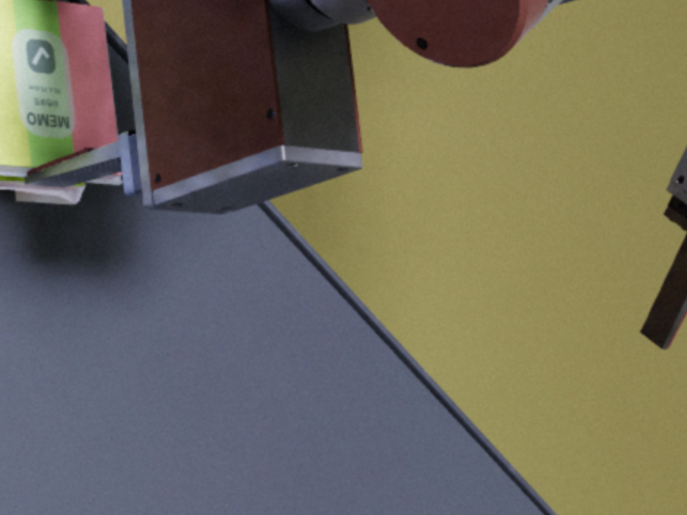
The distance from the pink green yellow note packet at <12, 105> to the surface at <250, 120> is 0.16m.
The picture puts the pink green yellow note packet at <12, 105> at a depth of 1.15m.
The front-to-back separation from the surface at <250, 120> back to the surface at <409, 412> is 0.29m.
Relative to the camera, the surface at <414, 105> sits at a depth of 3.15m.
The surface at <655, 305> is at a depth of 1.65m.
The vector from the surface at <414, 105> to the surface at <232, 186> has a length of 2.10m.
